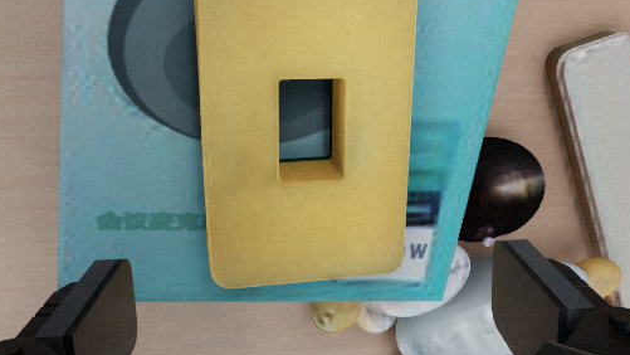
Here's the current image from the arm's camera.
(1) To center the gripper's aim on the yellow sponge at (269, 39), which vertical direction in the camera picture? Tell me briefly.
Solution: Up, in the image.
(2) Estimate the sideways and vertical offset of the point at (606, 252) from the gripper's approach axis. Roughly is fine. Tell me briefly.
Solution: It's 17 cm right and 7 cm down.
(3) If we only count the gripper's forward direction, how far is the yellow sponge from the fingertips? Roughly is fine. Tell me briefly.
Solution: 4 cm forward.
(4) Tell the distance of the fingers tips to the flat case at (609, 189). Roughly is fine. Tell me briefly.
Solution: Estimated at 25 cm.
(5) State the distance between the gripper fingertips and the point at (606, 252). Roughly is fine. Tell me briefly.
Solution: 27 cm in a straight line.
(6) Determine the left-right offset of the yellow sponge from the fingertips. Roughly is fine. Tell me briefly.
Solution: 1 cm left, more or less.
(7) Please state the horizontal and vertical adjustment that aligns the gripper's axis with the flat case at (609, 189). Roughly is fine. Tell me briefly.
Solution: Move the gripper 17 cm right and 3 cm down.
